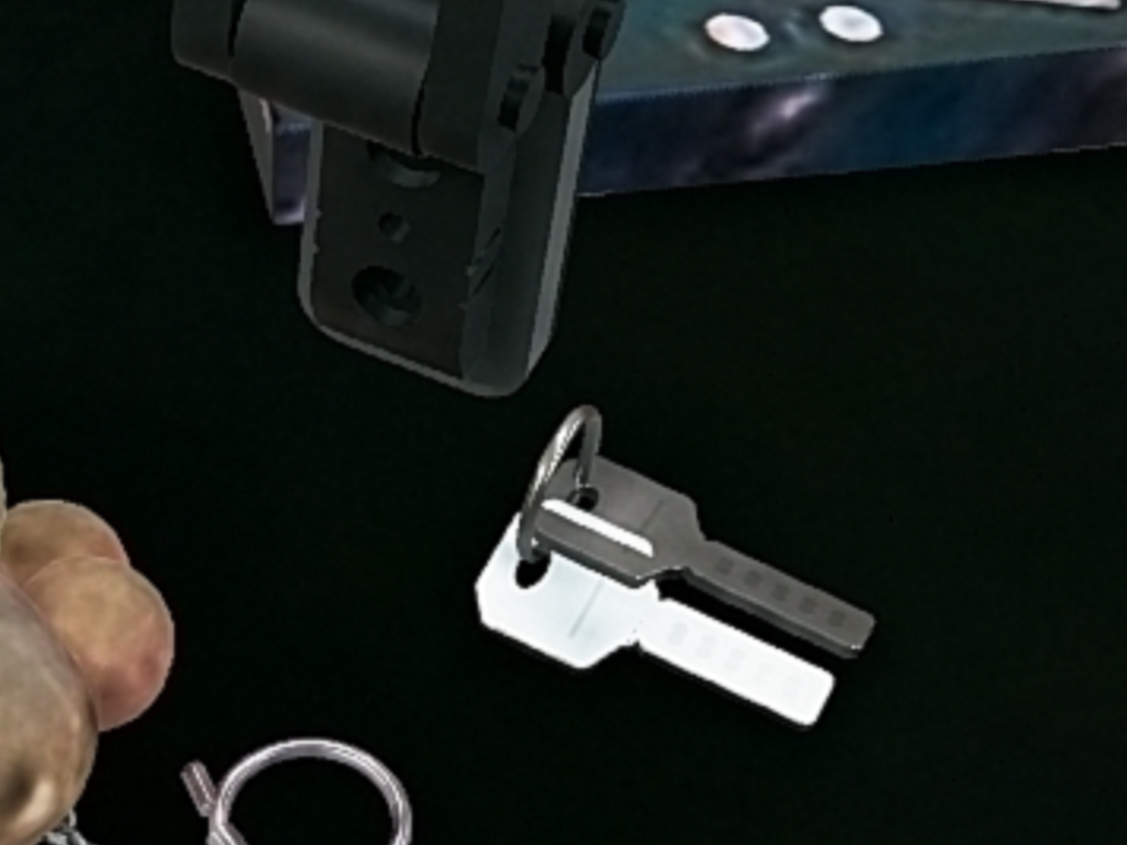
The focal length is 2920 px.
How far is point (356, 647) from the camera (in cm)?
33.8
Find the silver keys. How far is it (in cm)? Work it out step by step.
Location: (584, 596)
Edge pixels: (522, 509), (826, 699)
Span in the image = sqrt((826 - 522)**2 + (699 - 509)**2) = 358 px
True span ~ 4.1 cm
Distance from the camera = focal length * true span / span in the image = 2920 * 4.1 / 358 = 33.4 cm
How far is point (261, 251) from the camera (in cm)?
38.2
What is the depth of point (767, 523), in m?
0.354
